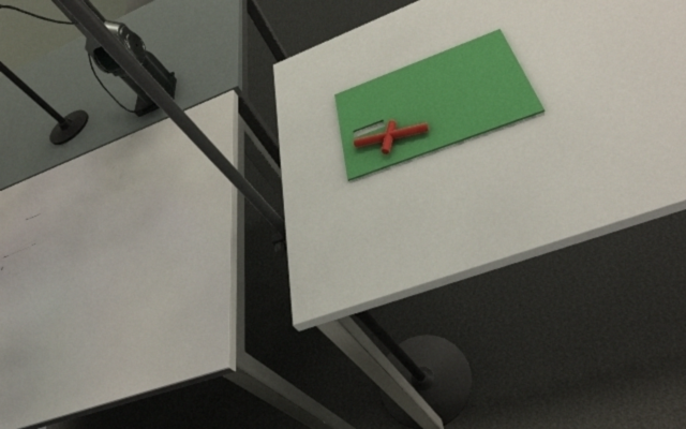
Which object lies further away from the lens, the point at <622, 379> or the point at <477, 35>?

point at <622, 379>

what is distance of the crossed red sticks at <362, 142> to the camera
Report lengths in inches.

31.8

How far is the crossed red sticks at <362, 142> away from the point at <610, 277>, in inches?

32.9

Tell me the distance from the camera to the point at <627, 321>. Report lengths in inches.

47.5

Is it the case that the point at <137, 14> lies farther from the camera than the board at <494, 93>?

Yes.

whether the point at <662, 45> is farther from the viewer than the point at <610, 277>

No.

